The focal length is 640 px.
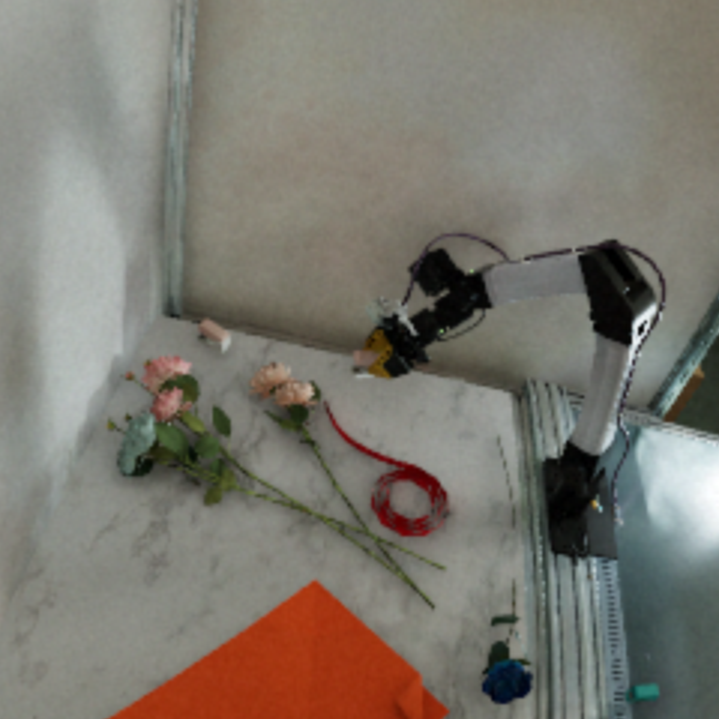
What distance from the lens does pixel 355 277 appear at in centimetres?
116.3

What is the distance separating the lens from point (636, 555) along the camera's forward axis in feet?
3.232

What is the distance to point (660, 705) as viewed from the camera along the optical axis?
78.2cm

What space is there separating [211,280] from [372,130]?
17.21 inches

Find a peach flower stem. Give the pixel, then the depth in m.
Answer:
(286, 393), 1.025 m

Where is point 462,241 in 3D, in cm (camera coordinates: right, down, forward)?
(18.3, -20.5, 109.4)

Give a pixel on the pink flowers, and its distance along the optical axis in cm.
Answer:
(166, 378), 97.8 cm

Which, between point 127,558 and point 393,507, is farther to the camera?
point 393,507

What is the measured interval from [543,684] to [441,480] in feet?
1.210

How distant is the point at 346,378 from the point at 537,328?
0.384 meters

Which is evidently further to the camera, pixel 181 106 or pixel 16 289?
pixel 181 106

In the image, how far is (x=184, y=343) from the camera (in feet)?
3.733

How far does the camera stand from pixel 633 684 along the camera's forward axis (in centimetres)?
80.3

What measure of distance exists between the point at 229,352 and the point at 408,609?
22.34 inches

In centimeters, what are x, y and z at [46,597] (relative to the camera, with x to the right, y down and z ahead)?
(-40.2, 31.7, 72.1)

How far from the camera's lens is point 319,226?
1100 mm

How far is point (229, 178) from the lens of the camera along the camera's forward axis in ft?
3.447

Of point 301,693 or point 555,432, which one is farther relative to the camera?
point 555,432

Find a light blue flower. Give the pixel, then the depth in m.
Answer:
[133,465], 0.888 m

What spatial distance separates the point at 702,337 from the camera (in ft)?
3.713
